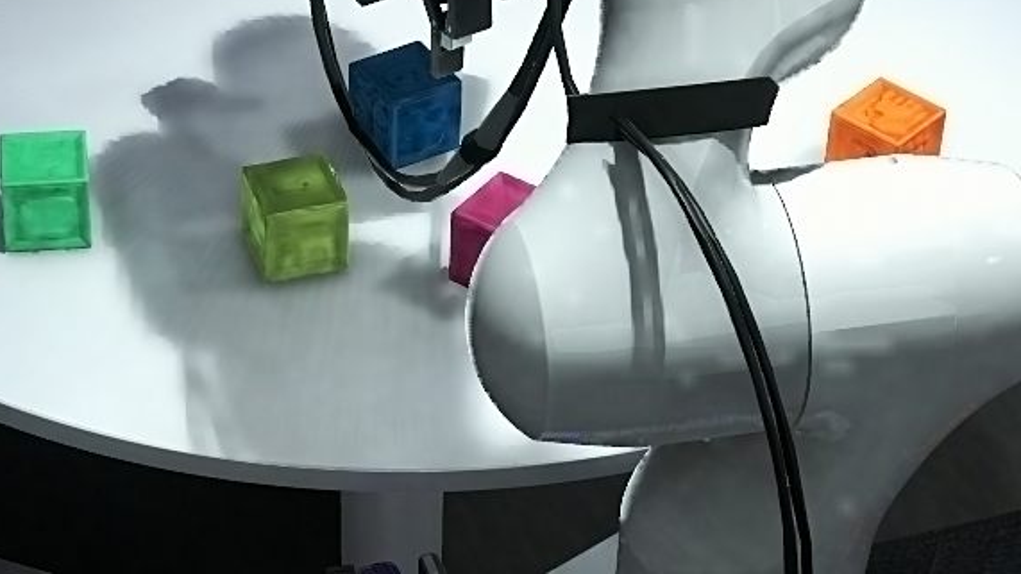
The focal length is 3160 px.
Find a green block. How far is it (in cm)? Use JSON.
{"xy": [59, 201], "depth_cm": 194.5}
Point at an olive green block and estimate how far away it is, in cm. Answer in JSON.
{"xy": [297, 215], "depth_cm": 192.1}
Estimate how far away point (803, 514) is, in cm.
122.5
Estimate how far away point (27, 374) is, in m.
1.87
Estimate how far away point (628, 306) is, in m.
1.27
